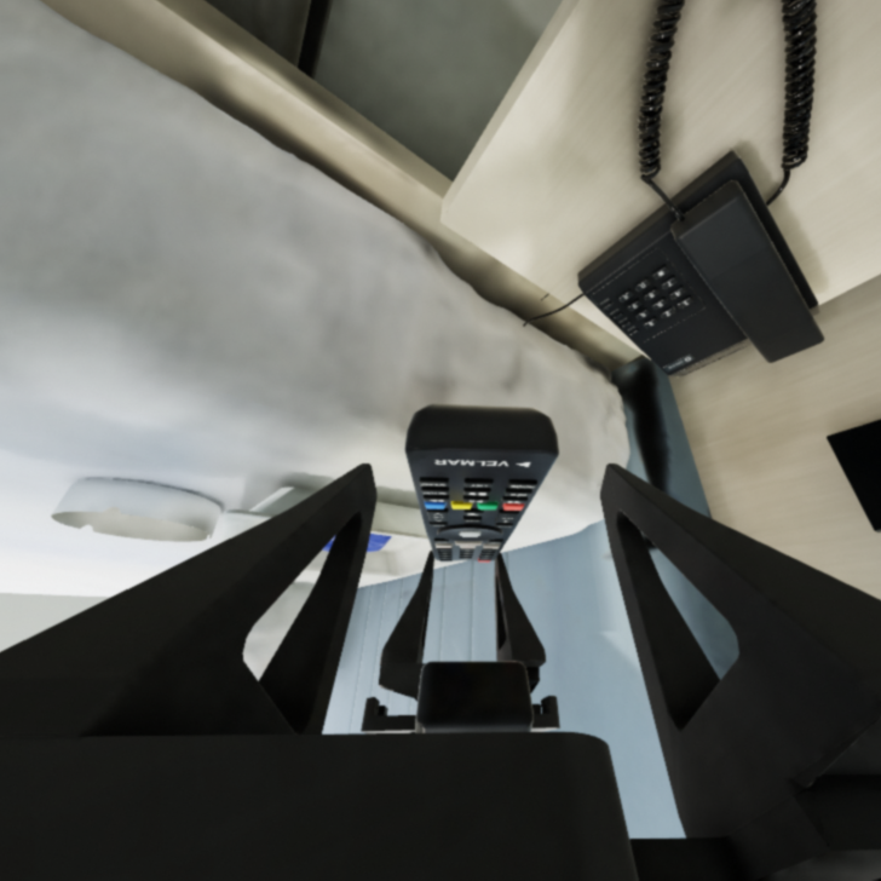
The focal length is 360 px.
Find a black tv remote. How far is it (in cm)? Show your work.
Location: (466, 489)
Edges: (412, 481), (540, 485)
Size in the image = sqrt((540 - 412)**2 + (485 - 481)**2) = 128 px
Real size ~ 4.5 cm
Distance = focal length * real size / size in the image = 360 * 4.5 / 128 = 12.7 cm
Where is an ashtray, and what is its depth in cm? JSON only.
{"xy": [194, 516], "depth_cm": 33.6}
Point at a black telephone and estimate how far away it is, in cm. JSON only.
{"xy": [763, 315], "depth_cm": 31.2}
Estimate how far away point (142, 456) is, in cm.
26.9
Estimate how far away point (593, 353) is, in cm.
52.5
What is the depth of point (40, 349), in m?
0.19
